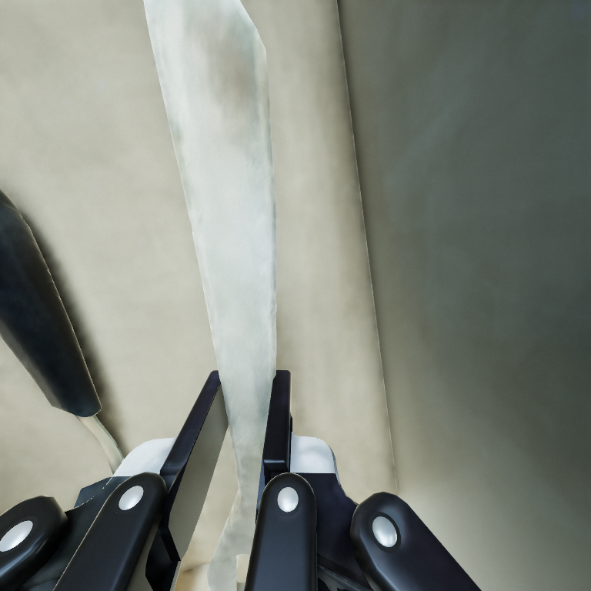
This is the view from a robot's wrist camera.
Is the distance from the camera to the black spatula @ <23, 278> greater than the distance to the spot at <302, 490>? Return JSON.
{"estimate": true}
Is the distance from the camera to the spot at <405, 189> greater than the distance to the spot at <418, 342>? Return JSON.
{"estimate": false}
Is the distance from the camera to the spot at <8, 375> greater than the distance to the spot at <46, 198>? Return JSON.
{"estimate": true}
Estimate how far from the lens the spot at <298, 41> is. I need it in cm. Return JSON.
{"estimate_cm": 9.6}
